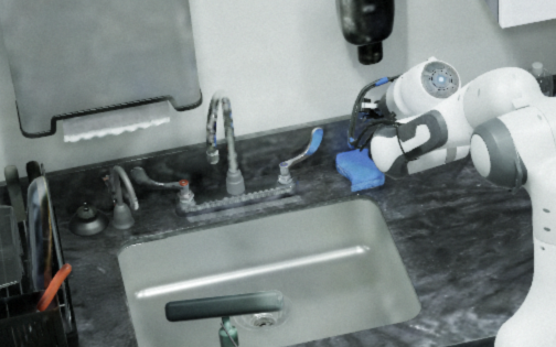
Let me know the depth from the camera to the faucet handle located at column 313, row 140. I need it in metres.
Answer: Approximately 3.69 meters.
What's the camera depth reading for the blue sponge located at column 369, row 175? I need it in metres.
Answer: Depth: 3.69 meters.
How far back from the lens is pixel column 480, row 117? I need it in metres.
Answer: Around 2.92 meters.
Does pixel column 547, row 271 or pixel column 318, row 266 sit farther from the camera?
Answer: Pixel column 318, row 266 is further away.
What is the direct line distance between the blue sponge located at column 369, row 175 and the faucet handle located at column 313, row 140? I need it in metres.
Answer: About 0.13 meters apart.
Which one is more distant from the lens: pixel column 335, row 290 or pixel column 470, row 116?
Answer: Pixel column 335, row 290 is the farther one.
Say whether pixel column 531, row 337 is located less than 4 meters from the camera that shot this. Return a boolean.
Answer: true
